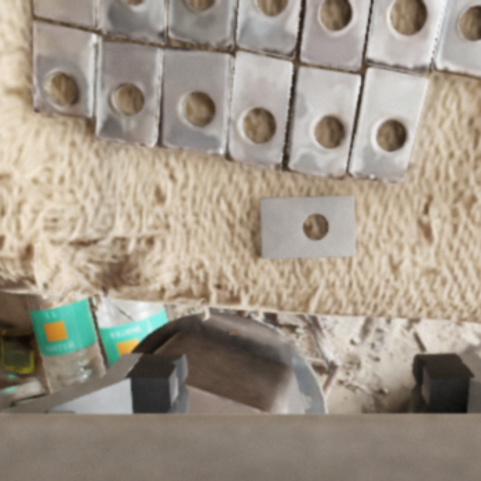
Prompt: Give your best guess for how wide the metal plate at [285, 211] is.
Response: 1.0 in or so.

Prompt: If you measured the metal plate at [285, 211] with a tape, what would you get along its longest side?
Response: 1.5 in, roughly.

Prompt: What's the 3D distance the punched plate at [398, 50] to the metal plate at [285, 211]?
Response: Close to 2.9 in.

